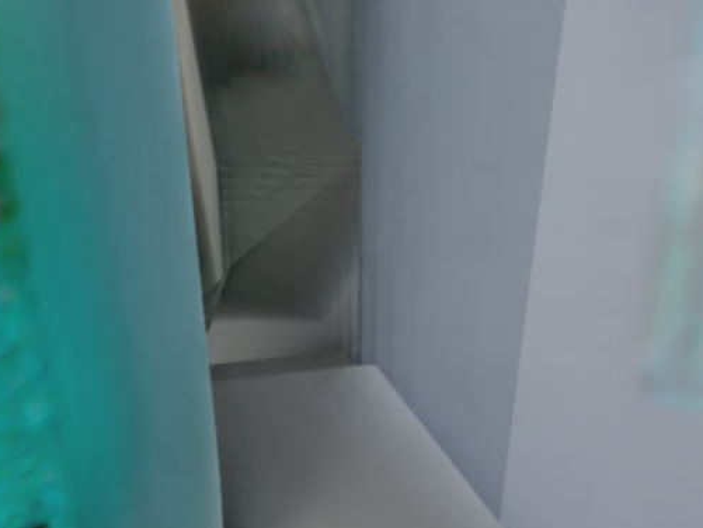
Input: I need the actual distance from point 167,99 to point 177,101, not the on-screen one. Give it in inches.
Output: 0.2 inches.
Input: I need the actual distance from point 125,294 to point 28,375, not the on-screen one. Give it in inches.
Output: 0.5 inches.
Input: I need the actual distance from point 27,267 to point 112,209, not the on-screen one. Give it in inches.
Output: 0.4 inches.
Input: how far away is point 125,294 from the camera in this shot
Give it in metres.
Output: 0.146 metres.
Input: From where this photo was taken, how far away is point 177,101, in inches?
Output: 6.0 inches.
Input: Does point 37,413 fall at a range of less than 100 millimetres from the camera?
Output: Nope.
